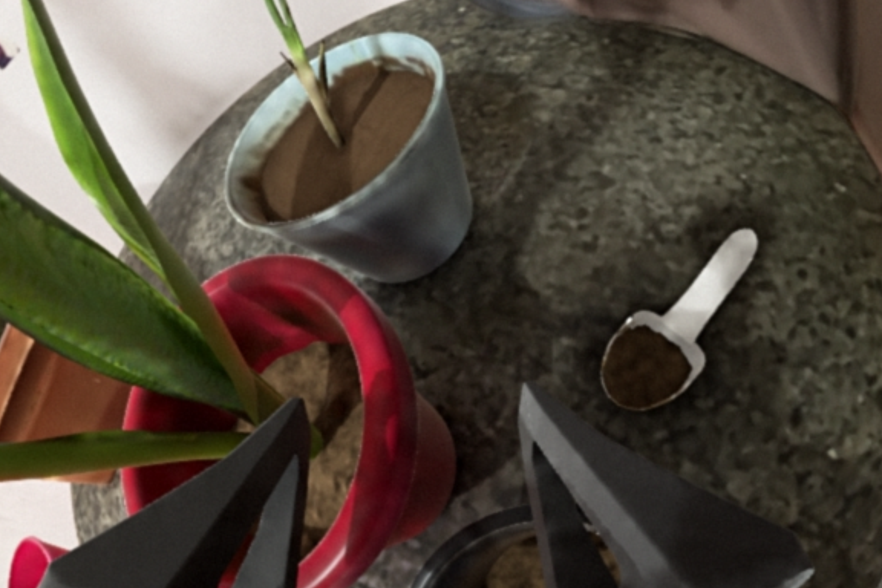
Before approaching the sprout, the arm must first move 6 centimeters to the left and 9 centimeters up.
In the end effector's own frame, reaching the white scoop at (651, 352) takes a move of 12 centimeters to the right, 5 centimeters down and 8 centimeters forward.
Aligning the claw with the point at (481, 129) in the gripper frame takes 6 centimeters to the right and 2 centimeters up.
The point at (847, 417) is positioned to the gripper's right.
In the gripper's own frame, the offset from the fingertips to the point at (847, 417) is 21 centimeters to the right, 6 centimeters down and 1 centimeter forward.
